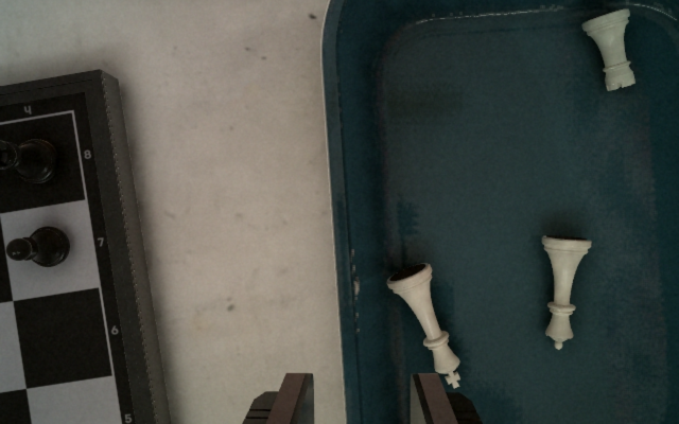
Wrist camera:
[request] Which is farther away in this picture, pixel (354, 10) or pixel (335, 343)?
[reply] pixel (335, 343)
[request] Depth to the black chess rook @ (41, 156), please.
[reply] ~224 millimeters
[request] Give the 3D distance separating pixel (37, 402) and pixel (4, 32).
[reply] ~156 millimeters
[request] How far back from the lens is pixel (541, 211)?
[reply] ~238 millimeters
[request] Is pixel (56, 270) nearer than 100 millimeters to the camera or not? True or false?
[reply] false
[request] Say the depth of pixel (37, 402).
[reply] ~232 millimeters
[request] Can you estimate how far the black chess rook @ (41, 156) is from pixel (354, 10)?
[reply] ~131 millimeters
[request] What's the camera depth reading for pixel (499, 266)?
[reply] ~239 millimeters
